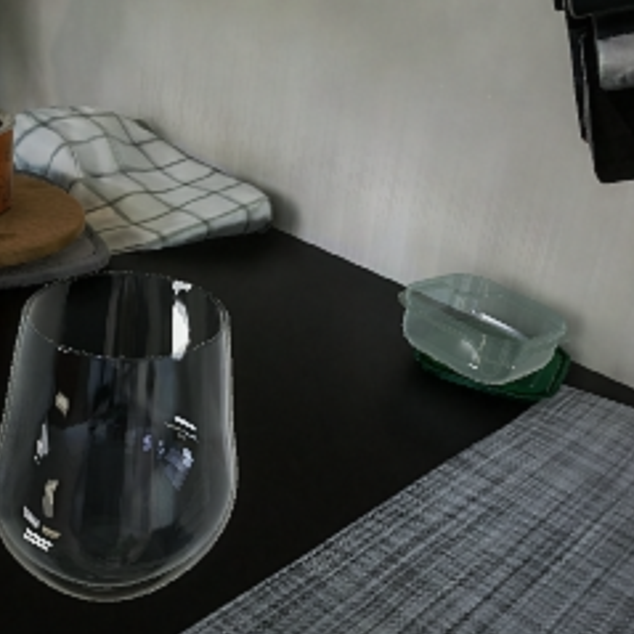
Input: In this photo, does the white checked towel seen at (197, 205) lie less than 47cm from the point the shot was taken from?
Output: no
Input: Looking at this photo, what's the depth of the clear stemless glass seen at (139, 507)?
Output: approximately 32.3cm
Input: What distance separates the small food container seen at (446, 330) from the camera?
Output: approximately 53.0cm
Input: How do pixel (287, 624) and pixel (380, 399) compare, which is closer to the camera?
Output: pixel (287, 624)
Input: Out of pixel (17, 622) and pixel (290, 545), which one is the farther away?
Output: pixel (290, 545)
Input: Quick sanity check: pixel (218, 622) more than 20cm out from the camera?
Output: yes
